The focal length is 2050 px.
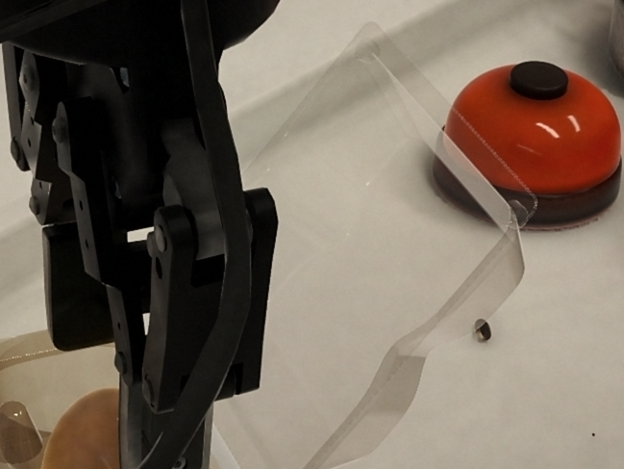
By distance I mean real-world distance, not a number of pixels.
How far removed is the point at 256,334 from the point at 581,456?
0.212m

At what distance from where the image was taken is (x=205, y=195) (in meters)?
0.439

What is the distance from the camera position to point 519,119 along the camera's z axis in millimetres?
736

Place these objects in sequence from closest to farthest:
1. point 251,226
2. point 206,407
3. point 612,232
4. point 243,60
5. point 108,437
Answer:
point 206,407
point 251,226
point 108,437
point 612,232
point 243,60

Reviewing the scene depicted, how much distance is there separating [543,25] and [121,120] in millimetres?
449

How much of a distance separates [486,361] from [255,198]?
25.6cm

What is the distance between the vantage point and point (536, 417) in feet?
2.153

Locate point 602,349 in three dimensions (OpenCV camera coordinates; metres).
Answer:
(0.098, 0.038, 0.688)

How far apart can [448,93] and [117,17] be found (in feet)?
1.317

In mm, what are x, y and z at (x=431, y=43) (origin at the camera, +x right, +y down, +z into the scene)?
(49, -78, 836)

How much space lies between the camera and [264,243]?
0.441 m

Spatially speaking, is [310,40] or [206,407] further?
[310,40]

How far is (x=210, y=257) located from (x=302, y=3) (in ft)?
1.500

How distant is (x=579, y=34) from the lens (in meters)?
0.870

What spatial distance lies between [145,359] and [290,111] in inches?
12.74

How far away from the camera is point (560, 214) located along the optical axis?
2.432 ft

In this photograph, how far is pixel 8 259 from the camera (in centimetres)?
68.7

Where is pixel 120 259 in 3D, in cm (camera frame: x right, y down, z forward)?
(-4.4, 0.6, 47.3)

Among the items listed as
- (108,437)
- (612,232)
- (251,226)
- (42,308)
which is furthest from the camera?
(612,232)

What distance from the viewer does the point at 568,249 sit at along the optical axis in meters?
0.736

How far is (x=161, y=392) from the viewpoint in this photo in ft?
1.508

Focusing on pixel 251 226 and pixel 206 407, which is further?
pixel 251 226
